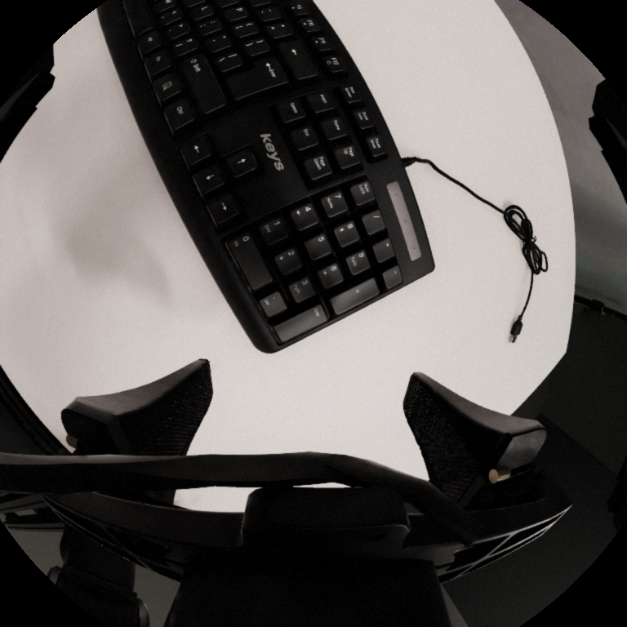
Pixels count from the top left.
So how far away from us is the black keyboard near (220, 93) in this picture? Answer in cm.
Answer:
10.0 cm
Can you tell me which is farther away, the keyboard usb cable near (517, 329) or the spot at (155, 88)?
Answer:
The keyboard usb cable near (517, 329)
What's the distance from my viewpoint to the spot at (518, 518)? Answer in cm.
Answer:
3.3 cm
